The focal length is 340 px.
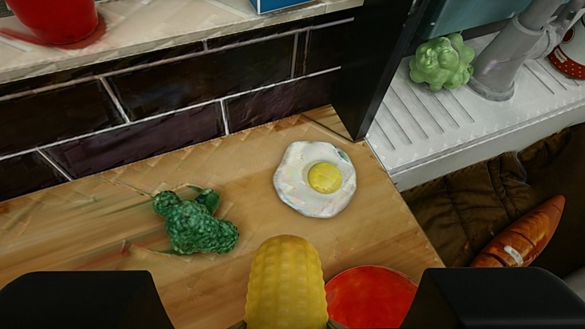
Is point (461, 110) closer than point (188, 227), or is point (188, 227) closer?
point (188, 227)

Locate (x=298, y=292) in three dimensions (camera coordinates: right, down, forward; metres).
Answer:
(0.002, 0.051, 0.135)

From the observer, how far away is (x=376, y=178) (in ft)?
0.94

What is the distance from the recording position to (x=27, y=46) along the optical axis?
17.6 cm

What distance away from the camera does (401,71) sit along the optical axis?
0.35 m

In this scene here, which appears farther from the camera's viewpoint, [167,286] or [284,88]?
[284,88]

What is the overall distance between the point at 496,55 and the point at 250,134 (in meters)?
0.24

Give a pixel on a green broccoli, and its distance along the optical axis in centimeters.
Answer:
(203, 229), 22.0 centimeters

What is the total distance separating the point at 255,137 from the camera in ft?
0.98

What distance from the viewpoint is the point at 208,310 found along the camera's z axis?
226 mm

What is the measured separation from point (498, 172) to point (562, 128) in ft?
0.34

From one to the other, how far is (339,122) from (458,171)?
16.8cm

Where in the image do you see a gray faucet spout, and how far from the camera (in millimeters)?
(543,9), 276 millimeters

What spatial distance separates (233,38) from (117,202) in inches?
6.05

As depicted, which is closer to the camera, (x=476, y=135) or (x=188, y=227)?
(x=188, y=227)

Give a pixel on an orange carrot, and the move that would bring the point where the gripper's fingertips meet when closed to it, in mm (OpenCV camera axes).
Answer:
(529, 239), offset (255, 7, 207)

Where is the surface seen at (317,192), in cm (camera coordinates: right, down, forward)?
(2.0, 2.2, 27.0)

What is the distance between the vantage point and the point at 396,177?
0.31m

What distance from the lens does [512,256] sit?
347 mm

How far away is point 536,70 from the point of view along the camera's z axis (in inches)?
14.60

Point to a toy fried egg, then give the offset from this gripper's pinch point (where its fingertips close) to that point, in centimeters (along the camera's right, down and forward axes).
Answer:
[322,194], offset (2.8, -4.8, 11.9)

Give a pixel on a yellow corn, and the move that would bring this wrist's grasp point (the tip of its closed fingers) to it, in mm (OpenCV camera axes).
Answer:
(284, 262), offset (0, -32, -9)
